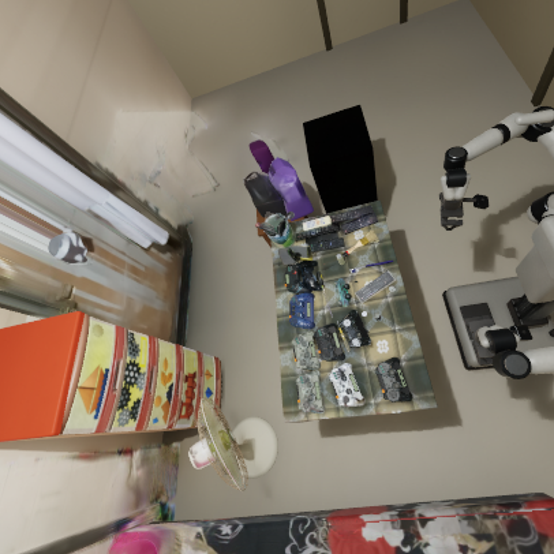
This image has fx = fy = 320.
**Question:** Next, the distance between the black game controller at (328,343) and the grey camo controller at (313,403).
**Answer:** 23 centimetres

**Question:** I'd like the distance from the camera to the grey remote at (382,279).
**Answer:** 132 centimetres

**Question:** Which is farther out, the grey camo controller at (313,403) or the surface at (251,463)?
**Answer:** The surface at (251,463)

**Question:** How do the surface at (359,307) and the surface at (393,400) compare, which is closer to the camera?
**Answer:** The surface at (393,400)

